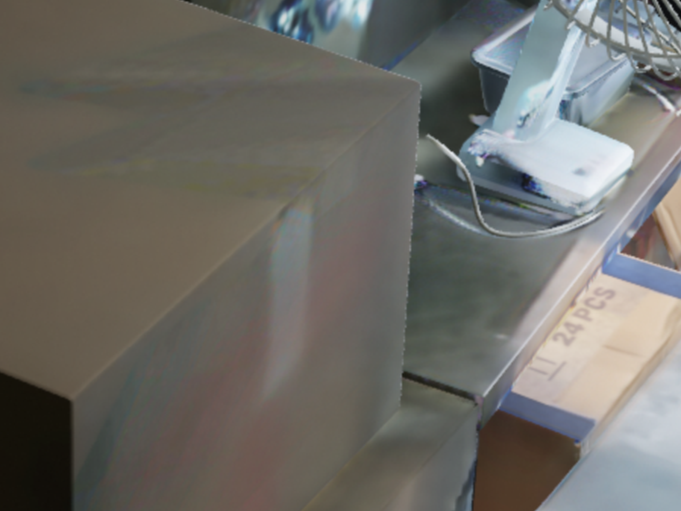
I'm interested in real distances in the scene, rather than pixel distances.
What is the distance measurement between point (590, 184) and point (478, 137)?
0.095 metres

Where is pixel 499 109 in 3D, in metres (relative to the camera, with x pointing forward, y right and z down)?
(2.579, 0.122, -0.111)

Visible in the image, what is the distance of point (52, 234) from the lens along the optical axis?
203.6 cm

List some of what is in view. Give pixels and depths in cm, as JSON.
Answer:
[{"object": "white electric fan", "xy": [560, 172], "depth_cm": 255.2}]

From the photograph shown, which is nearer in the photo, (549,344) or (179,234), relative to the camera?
(179,234)

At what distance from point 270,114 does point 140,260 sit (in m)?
0.182

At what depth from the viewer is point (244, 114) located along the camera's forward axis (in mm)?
2155

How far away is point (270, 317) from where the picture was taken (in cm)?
210.7

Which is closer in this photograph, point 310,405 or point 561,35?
point 310,405

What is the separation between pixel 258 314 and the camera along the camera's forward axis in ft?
6.854

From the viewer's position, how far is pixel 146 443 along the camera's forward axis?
200.8cm

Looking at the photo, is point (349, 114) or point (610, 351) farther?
point (610, 351)

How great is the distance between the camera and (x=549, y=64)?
2.547m

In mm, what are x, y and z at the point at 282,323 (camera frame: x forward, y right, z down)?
(2126, -36, 43)

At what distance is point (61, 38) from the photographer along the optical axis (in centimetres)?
222.0

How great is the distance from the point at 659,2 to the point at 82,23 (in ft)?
1.586

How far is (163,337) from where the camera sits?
77.99 inches

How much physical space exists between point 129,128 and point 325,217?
0.447 feet
